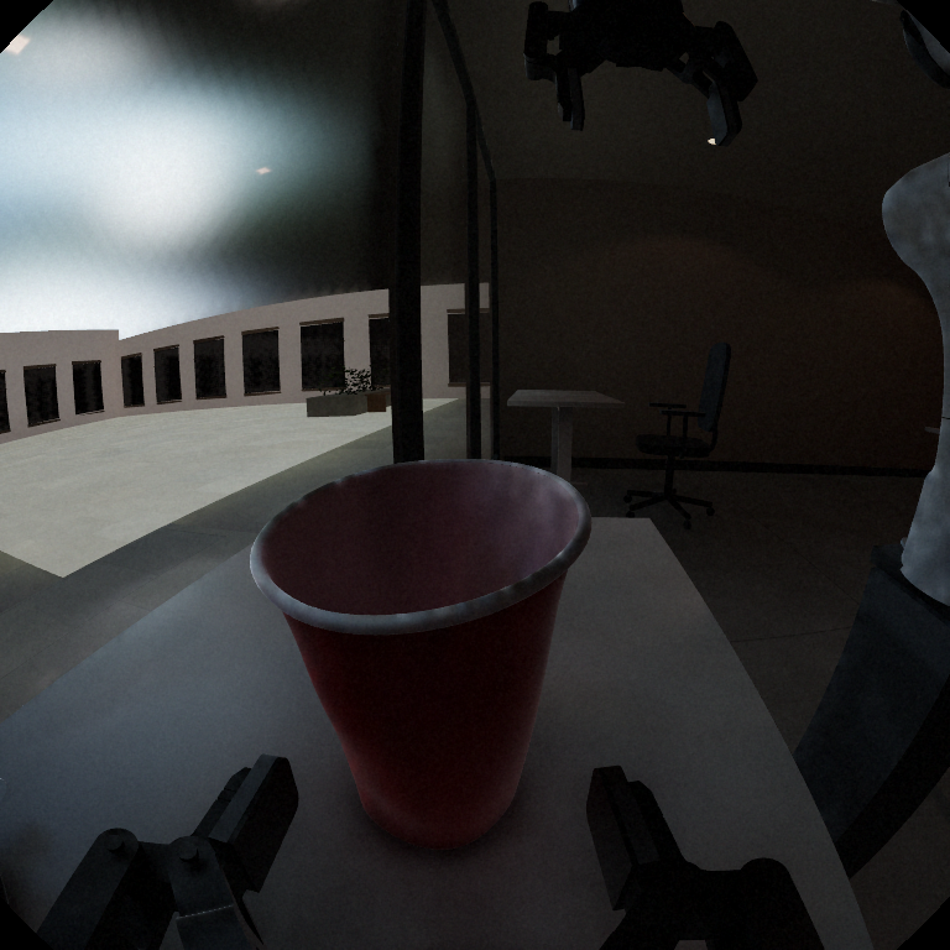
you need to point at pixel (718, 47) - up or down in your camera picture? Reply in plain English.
Nudge it up.
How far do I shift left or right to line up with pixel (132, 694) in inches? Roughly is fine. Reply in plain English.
Close to 7 inches to the left.
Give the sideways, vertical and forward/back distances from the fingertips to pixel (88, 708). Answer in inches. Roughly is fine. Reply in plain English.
Roughly 8 inches to the left, 2 inches down and 2 inches forward.
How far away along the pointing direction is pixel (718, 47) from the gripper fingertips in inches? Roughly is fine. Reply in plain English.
About 3 inches.
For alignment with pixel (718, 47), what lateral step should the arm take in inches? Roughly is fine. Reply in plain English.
Around 7 inches to the right.
